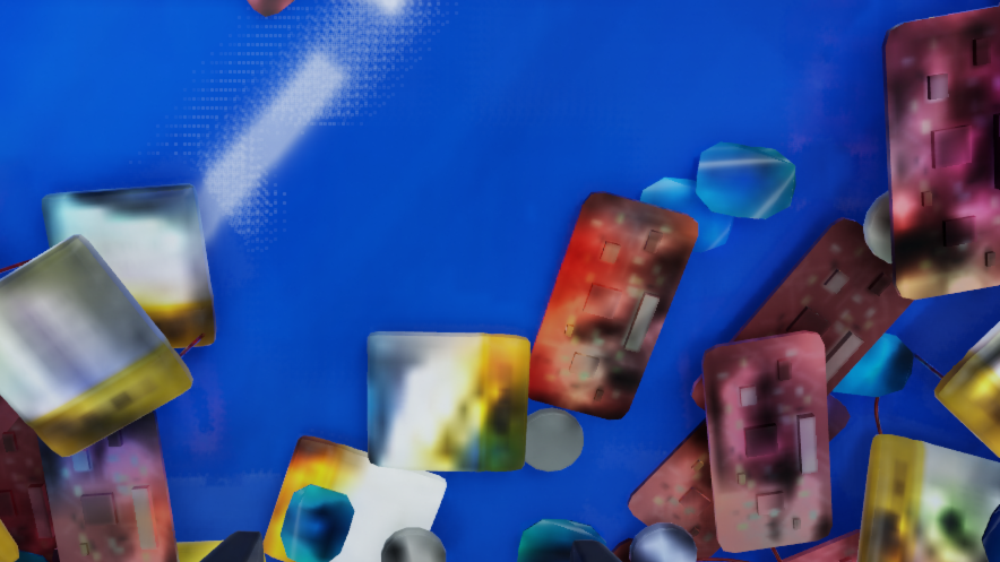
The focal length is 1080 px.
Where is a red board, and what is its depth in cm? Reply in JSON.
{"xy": [575, 335], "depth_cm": 15.7}
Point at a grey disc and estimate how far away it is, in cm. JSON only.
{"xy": [554, 450], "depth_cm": 16.3}
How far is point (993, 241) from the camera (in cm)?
13.1
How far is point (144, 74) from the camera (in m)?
0.148
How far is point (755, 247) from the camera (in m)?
0.154
